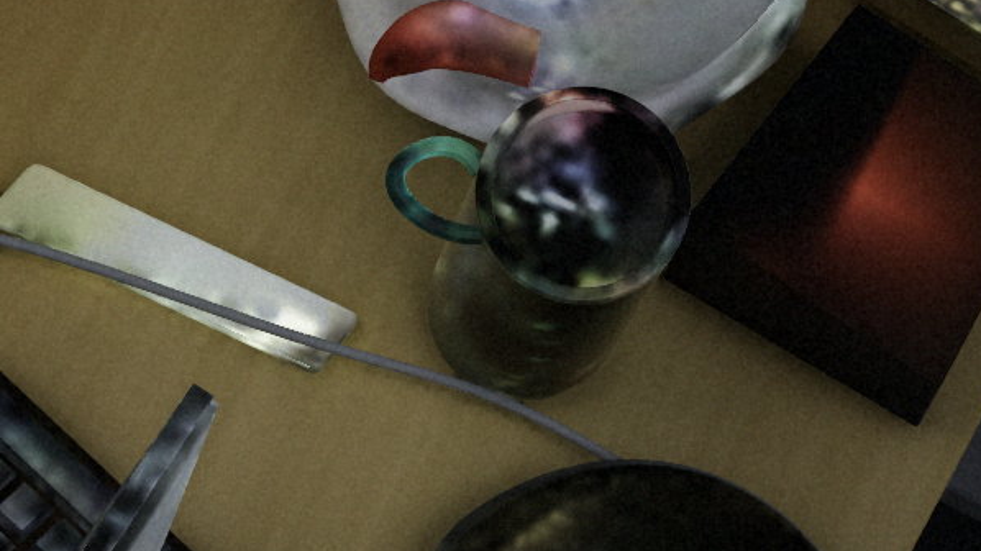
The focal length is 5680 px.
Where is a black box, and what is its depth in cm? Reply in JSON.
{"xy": [865, 197], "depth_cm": 213.1}
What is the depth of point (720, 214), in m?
2.11
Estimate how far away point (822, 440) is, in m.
2.16
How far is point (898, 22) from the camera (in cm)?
222.2
